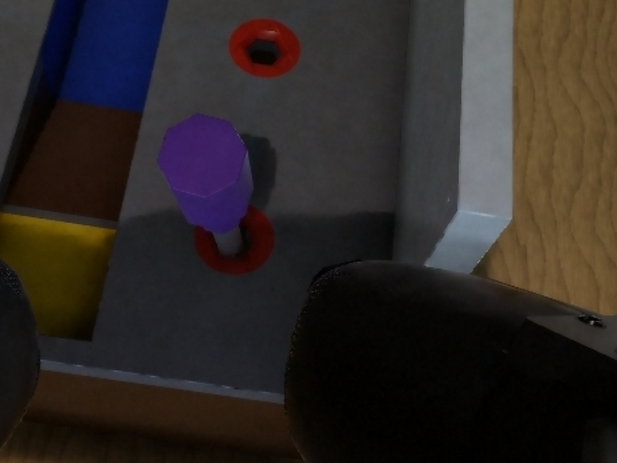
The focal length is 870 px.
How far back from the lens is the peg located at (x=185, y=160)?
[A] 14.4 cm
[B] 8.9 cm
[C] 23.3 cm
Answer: A
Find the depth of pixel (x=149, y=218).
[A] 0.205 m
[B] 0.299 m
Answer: A
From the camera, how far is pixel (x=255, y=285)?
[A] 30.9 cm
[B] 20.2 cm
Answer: B
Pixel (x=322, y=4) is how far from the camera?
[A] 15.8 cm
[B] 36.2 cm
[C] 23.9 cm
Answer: C
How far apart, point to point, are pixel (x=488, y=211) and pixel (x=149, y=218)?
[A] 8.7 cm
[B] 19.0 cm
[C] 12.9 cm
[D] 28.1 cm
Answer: A
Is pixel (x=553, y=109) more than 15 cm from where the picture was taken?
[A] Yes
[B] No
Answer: A
